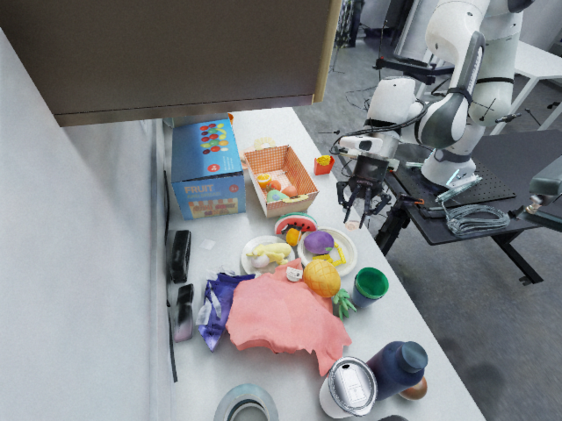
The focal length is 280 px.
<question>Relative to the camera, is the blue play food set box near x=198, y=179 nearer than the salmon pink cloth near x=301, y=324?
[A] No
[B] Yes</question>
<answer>A</answer>
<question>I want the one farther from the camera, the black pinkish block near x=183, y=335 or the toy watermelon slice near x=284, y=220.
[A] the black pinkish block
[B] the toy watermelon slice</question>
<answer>B</answer>
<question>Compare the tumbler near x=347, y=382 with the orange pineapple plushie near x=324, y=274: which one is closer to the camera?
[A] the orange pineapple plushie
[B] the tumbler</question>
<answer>B</answer>
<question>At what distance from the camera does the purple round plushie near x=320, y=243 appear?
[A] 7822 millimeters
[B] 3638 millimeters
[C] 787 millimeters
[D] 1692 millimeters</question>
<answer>C</answer>
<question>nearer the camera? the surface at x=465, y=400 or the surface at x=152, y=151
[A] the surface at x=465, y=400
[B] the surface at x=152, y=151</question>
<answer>A</answer>
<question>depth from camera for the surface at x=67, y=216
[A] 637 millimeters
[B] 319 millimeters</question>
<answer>B</answer>
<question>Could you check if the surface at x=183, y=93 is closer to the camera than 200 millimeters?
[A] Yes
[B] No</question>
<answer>B</answer>
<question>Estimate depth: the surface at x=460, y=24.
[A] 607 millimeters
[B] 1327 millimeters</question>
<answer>A</answer>
